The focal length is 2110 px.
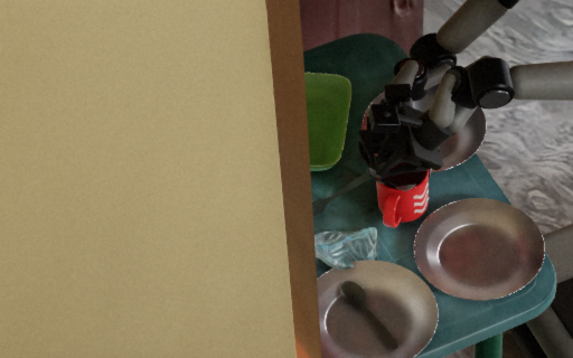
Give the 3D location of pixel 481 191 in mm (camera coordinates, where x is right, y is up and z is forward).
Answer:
(321, -21, 3480)

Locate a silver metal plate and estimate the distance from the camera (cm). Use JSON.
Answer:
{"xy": [484, 253], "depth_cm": 339.3}

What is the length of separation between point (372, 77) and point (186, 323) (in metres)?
0.87

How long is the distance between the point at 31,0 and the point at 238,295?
0.70 m

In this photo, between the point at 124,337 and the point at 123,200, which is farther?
the point at 124,337

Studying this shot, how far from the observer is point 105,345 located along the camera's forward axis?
289.0cm

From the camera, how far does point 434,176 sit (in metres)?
3.51

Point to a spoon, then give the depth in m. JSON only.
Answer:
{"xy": [357, 295], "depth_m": 3.343}

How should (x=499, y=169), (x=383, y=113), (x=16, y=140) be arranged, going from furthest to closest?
(x=499, y=169) > (x=383, y=113) > (x=16, y=140)

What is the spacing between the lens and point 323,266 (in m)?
3.39

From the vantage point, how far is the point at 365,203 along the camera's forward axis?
3478 mm

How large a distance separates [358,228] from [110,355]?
66.4 centimetres

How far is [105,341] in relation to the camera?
288.4 cm

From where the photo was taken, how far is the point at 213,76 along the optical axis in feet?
8.55

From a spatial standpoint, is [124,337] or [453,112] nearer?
[124,337]

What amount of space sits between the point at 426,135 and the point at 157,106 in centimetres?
78.6

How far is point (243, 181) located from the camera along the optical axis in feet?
9.09

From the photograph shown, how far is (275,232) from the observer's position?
287.6 centimetres

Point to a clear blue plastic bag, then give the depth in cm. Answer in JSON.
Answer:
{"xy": [326, 244], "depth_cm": 338.2}

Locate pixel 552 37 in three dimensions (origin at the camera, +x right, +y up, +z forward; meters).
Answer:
(0.584, 0.311, 4.645)
